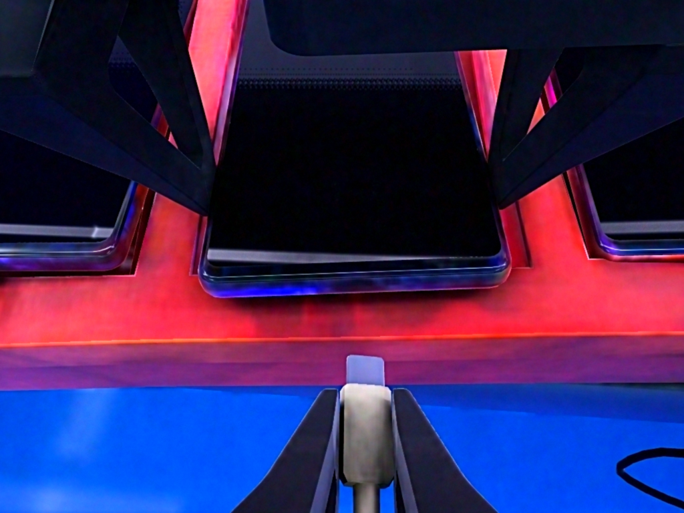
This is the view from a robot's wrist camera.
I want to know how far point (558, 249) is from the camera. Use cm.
approx. 14.4 centimetres
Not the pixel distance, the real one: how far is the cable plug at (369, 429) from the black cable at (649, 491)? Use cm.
approx. 28.8 centimetres
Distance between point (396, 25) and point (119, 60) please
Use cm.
approx. 15.7 centimetres
